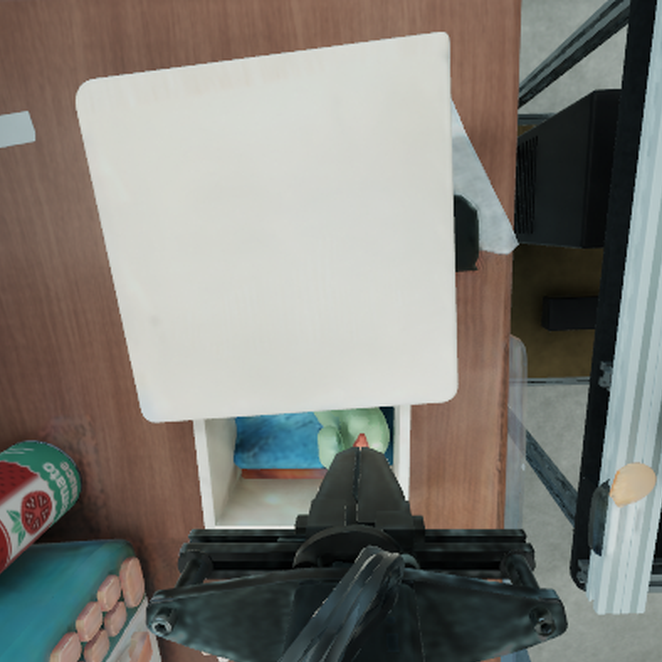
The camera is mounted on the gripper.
Prompt: In this image, how far are the gripper's fingertips from the surface at <128, 417>?
Response: 22.2 cm

Prompt: aim check on the surface at <289, 447>, tolerance 3 cm
Answer yes or no.
Response: no

